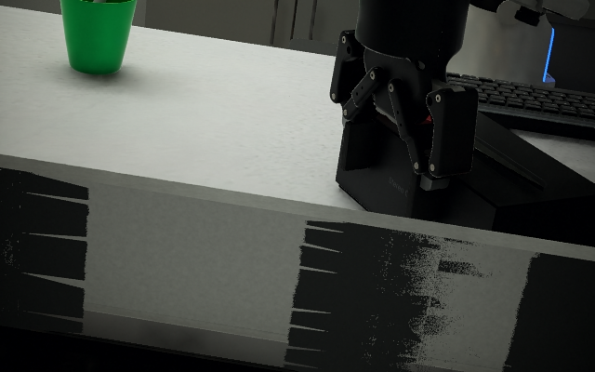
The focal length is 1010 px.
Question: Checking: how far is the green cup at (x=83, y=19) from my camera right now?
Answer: 0.982 m.

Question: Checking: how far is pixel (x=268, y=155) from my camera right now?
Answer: 0.887 m.

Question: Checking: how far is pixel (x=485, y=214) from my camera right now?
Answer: 0.669 m.

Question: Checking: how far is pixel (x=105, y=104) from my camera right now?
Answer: 0.948 m.

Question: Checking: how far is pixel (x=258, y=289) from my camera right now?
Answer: 0.603 m.

